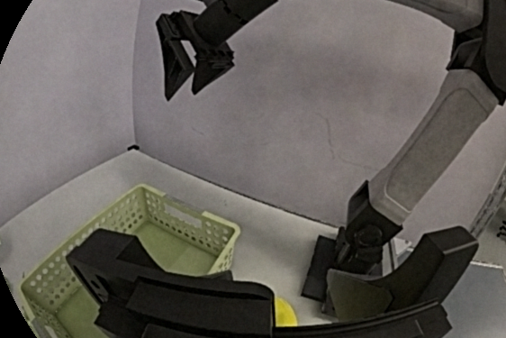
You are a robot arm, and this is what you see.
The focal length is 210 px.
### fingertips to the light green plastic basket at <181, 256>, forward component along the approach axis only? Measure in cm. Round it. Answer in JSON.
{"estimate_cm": 12}

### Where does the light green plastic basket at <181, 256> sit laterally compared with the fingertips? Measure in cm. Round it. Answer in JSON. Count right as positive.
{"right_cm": -16}

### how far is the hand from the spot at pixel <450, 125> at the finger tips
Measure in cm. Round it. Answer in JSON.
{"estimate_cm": 22}

